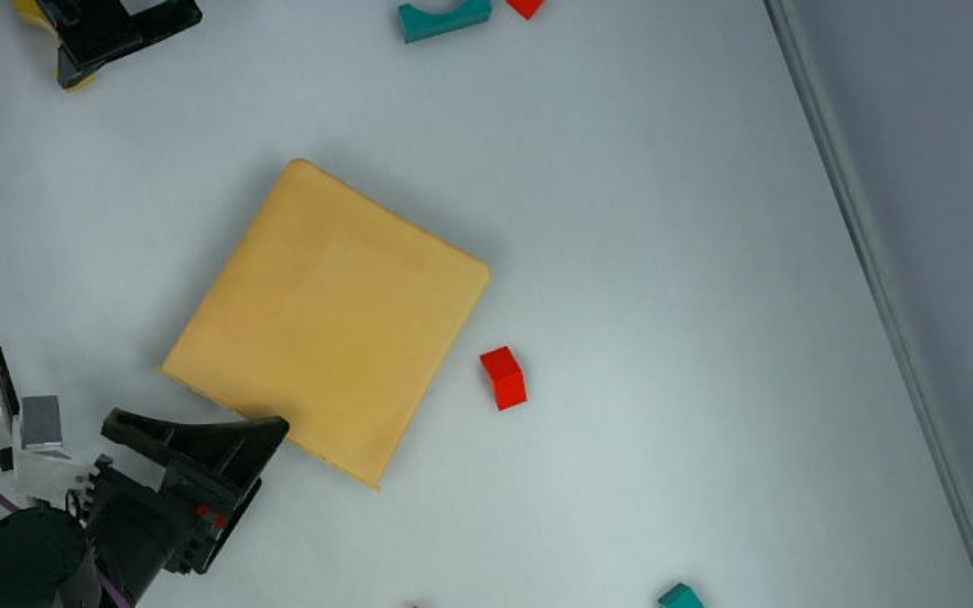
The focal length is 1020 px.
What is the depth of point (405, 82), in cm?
85.6
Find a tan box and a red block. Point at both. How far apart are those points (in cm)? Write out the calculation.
Tan box: pixel (330, 310), depth ≈ 76.0 cm
Red block: pixel (502, 380), depth ≈ 81.4 cm
Difference in the image plane ≈ 14.1 cm
Depth difference = 81.4 - 76.0 = 5.4 cm
Distance = √(difference in the image plane² + depth difference²) = √(14.1² + 5.4²) = 15.1 cm
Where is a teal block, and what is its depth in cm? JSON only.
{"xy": [415, 19], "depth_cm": 83.7}
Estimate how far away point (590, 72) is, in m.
0.880
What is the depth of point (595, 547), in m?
0.834
